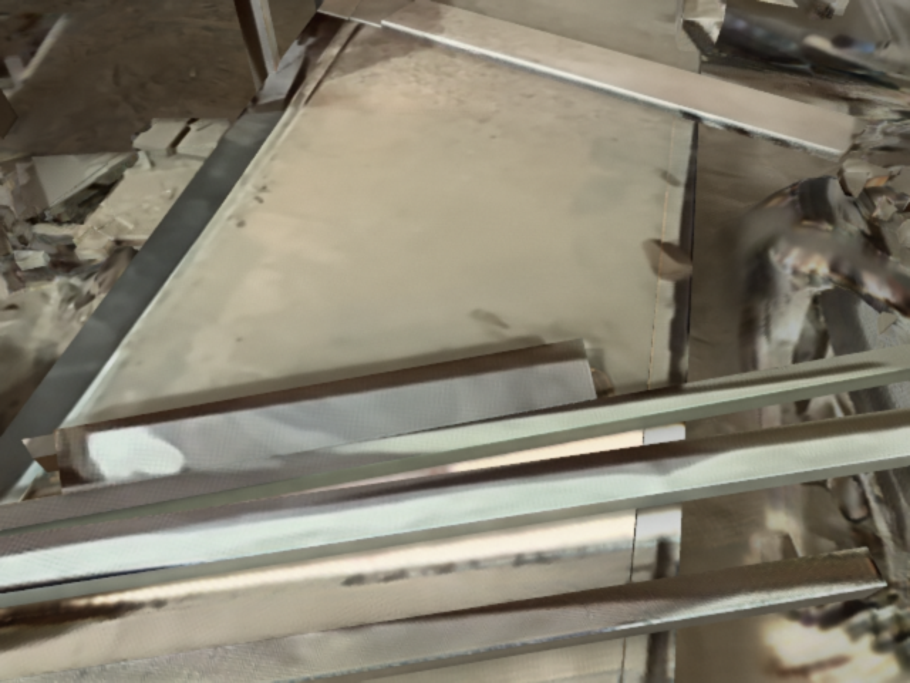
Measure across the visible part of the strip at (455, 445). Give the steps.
Actual size ~ 3.6 cm
Opposite edges: (452, 424), (458, 462)
Apparent size = sqrt((458 - 452)**2 + (462 - 424)**2) = 38 px
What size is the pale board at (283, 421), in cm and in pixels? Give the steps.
Actual size ~ 47.2 cm
Opposite edges: (58, 462), (589, 367)
Apparent size = sqrt((589 - 58)**2 + (462 - 367)**2) = 539 px
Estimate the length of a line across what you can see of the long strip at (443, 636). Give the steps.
Actual size ~ 4.3 cm
Opposite edges: (440, 612), (448, 667)
Apparent size = sqrt((448 - 440)**2 + (667 - 612)**2) = 56 px
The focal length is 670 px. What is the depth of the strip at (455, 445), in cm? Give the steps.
Distance = focal length * actual size / apparent size = 670 * 3.6 / 38 = 63.5 cm
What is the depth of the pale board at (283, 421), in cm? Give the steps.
Distance = focal length * actual size / apparent size = 670 * 47.2 / 539 = 58.7 cm
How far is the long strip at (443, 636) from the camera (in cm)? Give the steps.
Distance = focal length * actual size / apparent size = 670 * 4.3 / 56 = 51.4 cm
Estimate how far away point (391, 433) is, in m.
0.602
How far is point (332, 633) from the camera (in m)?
0.493
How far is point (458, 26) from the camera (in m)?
1.063
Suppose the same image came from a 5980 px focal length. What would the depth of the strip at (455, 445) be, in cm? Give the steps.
Distance = focal length * actual size / apparent size = 5980 * 3.6 / 38 = 566.5 cm
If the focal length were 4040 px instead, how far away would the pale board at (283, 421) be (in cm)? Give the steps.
Distance = focal length * actual size / apparent size = 4040 * 47.2 / 539 = 353.8 cm
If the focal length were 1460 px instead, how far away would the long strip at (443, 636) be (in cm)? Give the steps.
Distance = focal length * actual size / apparent size = 1460 * 4.3 / 56 = 112.1 cm
